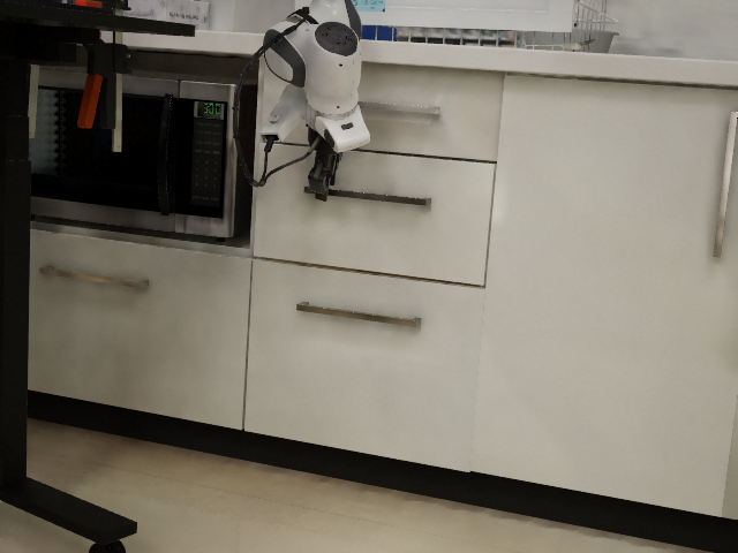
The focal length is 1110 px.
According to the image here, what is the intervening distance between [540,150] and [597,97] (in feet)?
0.431

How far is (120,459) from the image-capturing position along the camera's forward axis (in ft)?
7.350

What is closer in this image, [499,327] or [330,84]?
[330,84]

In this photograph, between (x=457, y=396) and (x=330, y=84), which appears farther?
(x=457, y=396)

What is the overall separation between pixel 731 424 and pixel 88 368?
4.150 ft

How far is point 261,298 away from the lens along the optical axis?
6.991 feet

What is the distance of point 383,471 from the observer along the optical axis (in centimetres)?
218.0

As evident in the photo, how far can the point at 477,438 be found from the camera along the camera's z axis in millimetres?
2019

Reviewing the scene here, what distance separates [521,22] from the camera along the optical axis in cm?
201.1

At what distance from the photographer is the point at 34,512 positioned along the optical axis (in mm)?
1763

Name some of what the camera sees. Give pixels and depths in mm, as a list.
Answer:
- cupboard door [633, 323]: 1895 mm
- drawer [162, 313]: 2208 mm

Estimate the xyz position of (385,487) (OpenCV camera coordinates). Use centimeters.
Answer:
(3.3, 41.8, 218.4)

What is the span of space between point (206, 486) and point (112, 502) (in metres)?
0.191

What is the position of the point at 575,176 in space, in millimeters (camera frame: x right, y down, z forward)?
(355, -171, 1894)

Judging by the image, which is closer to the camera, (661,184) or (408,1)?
(661,184)

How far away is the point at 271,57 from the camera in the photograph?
1810 millimetres

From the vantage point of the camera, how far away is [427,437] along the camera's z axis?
205.3 cm

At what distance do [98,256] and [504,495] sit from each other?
0.936 m
